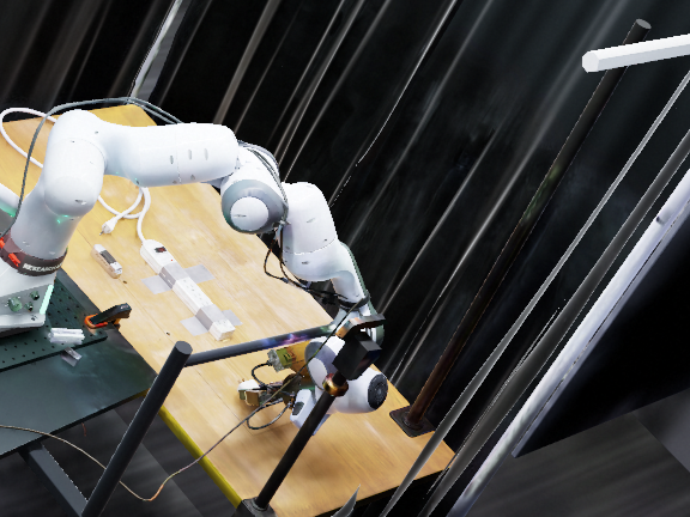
The range from the camera to the duct tape at 198,320 is 4.33 m.
Going straight from the spot at 201,512 to the duct tape at 198,320 covers 0.86 m.
A string stretched from the spot at 96,68 to the spot at 92,341 would measure 0.95 m.
The camera sees the spot at 189,54 at a depth of 4.75 m.
The distance of the spot at 332,442 from the spot at 318,345 is about 0.37 m.
The z-distance from the camera to the spot at 92,341 is 3.99 m.
